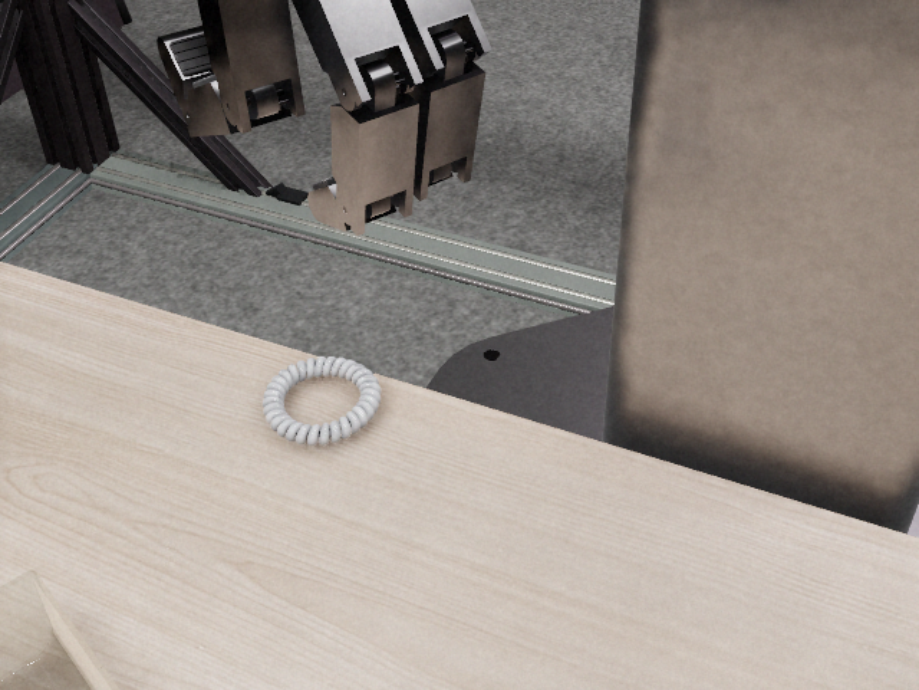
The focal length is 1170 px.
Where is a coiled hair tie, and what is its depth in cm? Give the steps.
Pixel: (371, 388)
Edge pixels: (265, 416), (378, 384)
Apparent size = √((378 − 265)² + (416 − 384)²) = 117 px
Physical size ≈ 5.2 cm
Distance = focal length × physical size ÷ apparent size = 1170 × 5.2 ÷ 117 = 52.0 cm
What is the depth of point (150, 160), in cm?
178.6
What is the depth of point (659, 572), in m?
0.460
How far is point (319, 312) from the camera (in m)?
1.543
